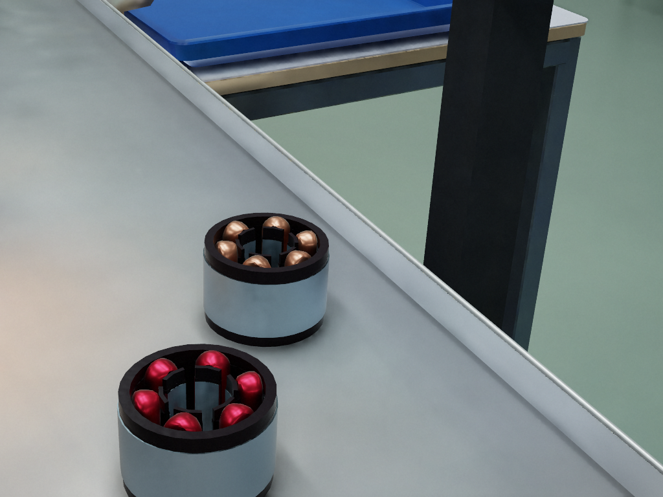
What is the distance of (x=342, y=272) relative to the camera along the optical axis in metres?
0.325

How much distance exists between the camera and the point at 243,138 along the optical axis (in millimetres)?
404

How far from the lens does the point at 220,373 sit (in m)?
0.237

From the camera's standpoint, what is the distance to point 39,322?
0.292 meters

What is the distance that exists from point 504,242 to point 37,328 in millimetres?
653

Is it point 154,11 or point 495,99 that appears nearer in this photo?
point 495,99

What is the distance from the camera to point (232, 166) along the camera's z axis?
0.390 m

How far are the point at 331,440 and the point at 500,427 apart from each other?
0.143ft

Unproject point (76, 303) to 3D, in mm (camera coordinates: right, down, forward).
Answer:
(-74, 16, 301)

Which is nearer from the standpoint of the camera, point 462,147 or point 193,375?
point 193,375

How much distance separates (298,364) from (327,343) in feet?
0.043

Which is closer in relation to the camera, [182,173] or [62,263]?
[62,263]

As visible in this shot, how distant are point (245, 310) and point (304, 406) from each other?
33 mm

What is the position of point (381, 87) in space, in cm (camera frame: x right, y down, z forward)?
(4.7, -15.0, 96.6)

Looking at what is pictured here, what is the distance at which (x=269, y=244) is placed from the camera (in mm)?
300

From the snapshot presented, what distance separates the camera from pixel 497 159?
33.50 inches

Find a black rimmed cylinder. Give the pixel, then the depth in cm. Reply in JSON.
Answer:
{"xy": [171, 447], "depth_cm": 21.6}

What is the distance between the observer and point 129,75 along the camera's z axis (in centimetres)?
47.0
